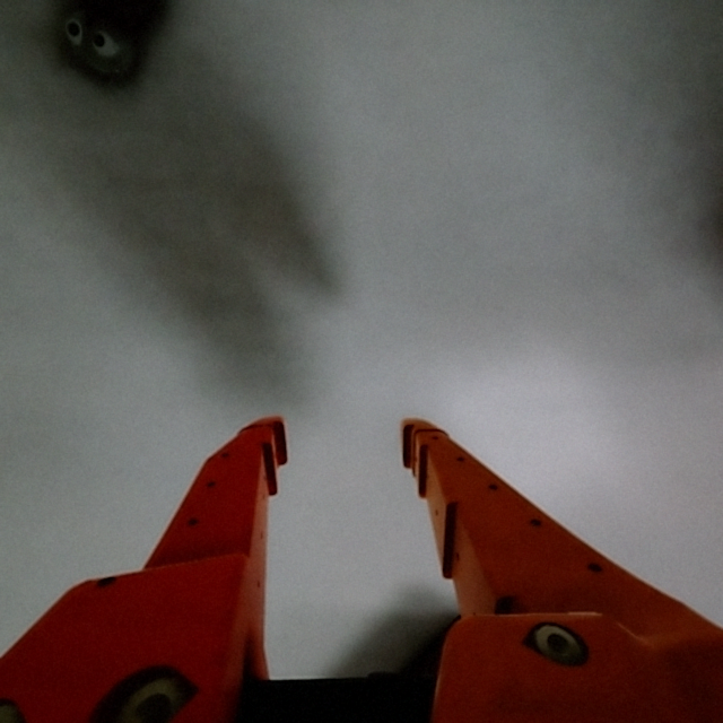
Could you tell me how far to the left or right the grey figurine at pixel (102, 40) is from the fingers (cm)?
6.5 cm left
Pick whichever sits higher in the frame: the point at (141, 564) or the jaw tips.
The jaw tips
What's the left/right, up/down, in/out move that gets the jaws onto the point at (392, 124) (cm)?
1.3 cm right; 7.9 cm up; 4.4 cm forward
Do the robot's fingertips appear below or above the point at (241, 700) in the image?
Above
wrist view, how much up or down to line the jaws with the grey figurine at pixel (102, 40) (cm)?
9.6 cm up
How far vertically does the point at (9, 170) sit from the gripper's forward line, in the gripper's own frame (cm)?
6.7 cm up
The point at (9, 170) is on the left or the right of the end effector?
Left
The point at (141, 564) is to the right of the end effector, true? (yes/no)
No
